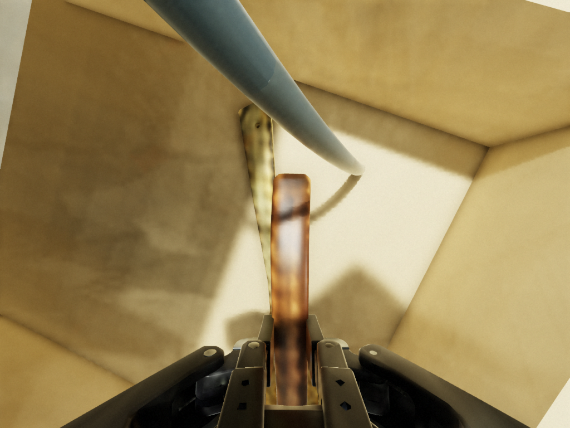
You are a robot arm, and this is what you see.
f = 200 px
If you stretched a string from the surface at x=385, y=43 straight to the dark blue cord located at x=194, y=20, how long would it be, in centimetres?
12.0 cm.

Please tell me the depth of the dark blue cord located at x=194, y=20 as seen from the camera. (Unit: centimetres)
2.3 cm.

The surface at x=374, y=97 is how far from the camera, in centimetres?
15.2 cm.

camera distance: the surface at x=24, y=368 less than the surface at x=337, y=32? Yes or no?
No.

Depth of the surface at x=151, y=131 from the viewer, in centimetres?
19.2 cm.

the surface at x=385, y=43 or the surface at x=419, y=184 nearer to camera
The surface at x=385, y=43.

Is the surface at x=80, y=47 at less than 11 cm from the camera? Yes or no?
No.

